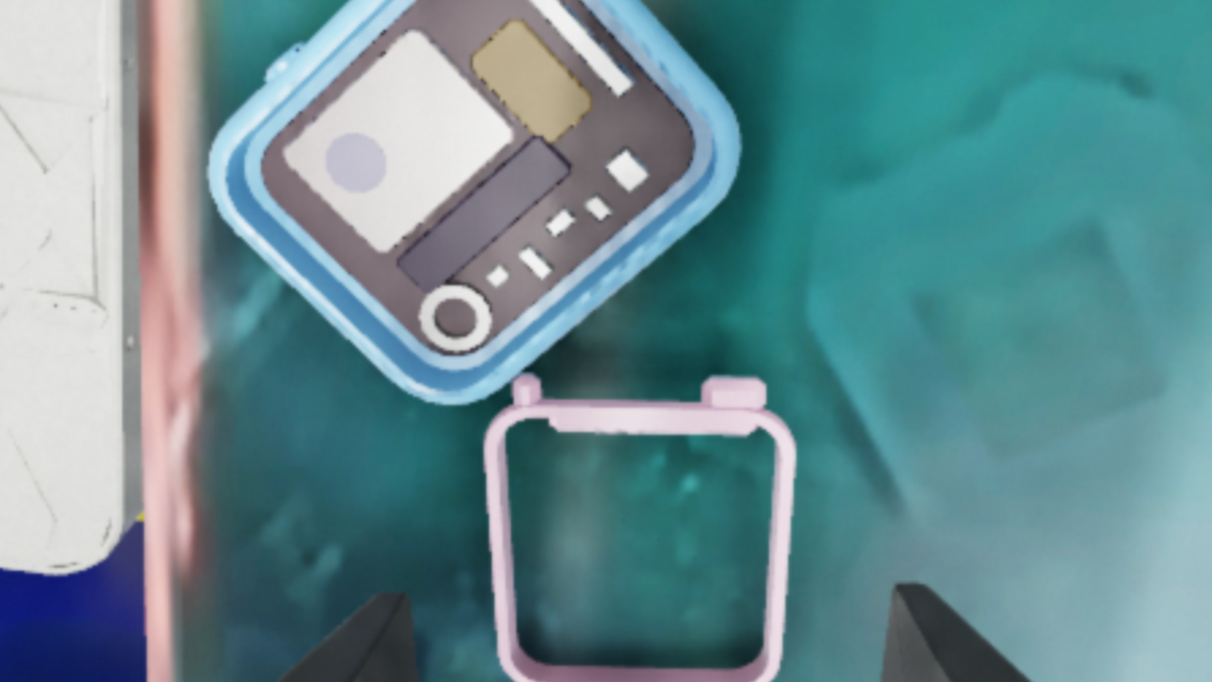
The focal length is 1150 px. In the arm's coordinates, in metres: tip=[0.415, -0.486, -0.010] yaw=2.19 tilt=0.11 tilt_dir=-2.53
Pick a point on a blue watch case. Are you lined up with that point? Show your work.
Blue watch case: at (419, 210)
Spot straight below the gripper: (651, 490)
Offset right in the image ≈ -0.024 m
Offset up in the image ≈ 0.037 m
Image right, in the arm's axes = (cos(yaw), sin(yaw)) = (cos(2.19), sin(2.19)) = (-0.580, 0.814)
Image up, in the arm's axes = (-sin(yaw), cos(yaw)) = (-0.814, -0.580)
Move = offset right · image right + offset up · image up = -0.024 · (-0.580, 0.814) + 0.037 · (-0.814, -0.580) = (-0.016, -0.041) m
New position = tip + move = (0.415, -0.486) + (-0.016, -0.041) = (0.399, -0.527) m
Distance to move = √((-0.016)² + (-0.041)²) = 0.044 m
Lined up (within 0.02 m)? 0.044 ≥ 0.02, so no
